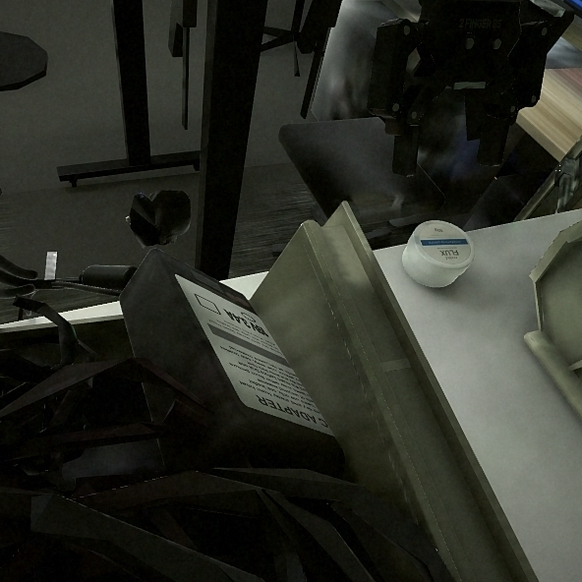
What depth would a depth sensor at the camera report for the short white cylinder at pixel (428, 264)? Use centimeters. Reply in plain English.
Looking through the camera, the short white cylinder at pixel (428, 264) is about 37.7 centimetres away.

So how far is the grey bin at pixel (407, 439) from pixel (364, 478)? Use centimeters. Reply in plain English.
The straight-line distance between the grey bin at pixel (407, 439) and pixel (364, 478) is 2.3 centimetres.

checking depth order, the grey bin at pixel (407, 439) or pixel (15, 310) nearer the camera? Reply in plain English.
The nearer to the camera, of the grey bin at pixel (407, 439) and pixel (15, 310), is the grey bin at pixel (407, 439).

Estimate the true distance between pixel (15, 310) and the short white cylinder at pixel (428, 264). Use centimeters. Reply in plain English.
distance from pixel (15, 310) to the short white cylinder at pixel (428, 264) is roughly 149.4 centimetres

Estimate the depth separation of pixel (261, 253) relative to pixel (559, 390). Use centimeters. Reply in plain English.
Measured from the camera, pixel (261, 253) sits behind pixel (559, 390) by 147.4 centimetres.

